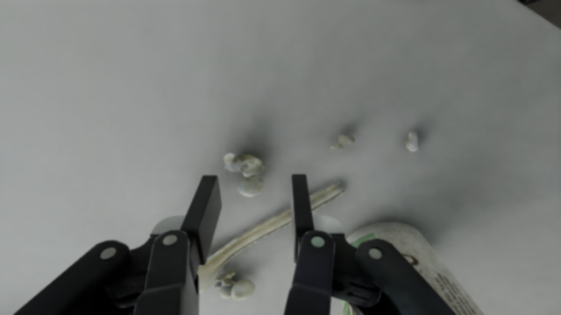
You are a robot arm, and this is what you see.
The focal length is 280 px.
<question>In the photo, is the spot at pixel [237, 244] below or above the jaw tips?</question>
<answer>The spot at pixel [237, 244] appears below the jaw tips in the photo.</answer>
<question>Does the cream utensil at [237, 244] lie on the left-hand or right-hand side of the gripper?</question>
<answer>Left.</answer>
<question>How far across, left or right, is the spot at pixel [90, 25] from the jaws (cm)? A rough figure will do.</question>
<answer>Left: 6 centimeters.</answer>
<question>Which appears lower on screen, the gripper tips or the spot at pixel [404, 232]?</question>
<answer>In the image, the spot at pixel [404, 232] appears lower than the gripper tips.</answer>
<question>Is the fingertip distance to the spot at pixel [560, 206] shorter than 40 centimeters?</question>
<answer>Yes.</answer>
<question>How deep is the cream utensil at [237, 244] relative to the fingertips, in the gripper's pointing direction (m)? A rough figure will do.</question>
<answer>0.01 meters.</answer>
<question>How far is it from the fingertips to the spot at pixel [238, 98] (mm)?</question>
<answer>46 millimeters.</answer>
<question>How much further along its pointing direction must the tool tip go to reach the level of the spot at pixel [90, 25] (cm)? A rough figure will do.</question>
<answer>1 centimeter.</answer>
